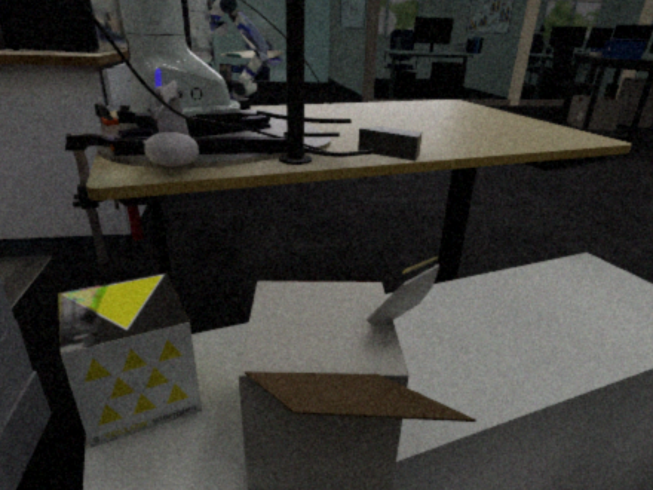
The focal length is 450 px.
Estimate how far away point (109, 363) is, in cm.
42.5
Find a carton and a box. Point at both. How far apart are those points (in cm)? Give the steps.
Carton: pixel (297, 363), depth ≈ 36.5 cm
Box: pixel (140, 319), depth ≈ 44.8 cm
Offset in the image plane ≈ 16.4 cm
Depth offset = 44.8 - 36.5 = 8.3 cm
Total distance = sqrt(offset in the image plane^2 + depth offset^2) = sqrt(16.4^2 + 8.3^2) = 18.4 cm
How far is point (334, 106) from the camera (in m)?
1.37
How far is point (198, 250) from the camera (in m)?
2.27
